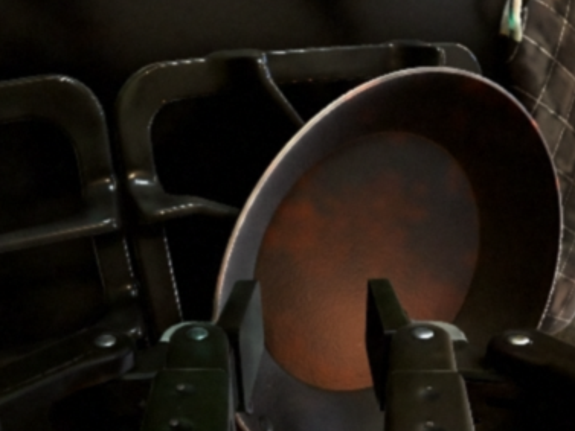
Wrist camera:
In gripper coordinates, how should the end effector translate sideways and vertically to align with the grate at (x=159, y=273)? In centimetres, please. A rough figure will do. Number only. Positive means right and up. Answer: [-7, -2]
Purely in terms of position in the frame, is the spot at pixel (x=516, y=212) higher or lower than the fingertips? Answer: higher
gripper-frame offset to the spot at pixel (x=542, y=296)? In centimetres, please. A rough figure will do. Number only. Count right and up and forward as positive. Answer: [13, -5, 12]
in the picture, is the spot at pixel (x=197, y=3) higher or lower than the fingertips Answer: higher
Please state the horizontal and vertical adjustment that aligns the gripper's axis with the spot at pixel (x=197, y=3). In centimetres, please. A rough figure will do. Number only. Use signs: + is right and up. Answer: [-6, 11]
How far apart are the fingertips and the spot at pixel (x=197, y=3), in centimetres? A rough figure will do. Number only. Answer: 17
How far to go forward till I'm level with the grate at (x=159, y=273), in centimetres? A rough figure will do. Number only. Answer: 8
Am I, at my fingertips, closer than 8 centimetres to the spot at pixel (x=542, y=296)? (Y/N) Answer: N
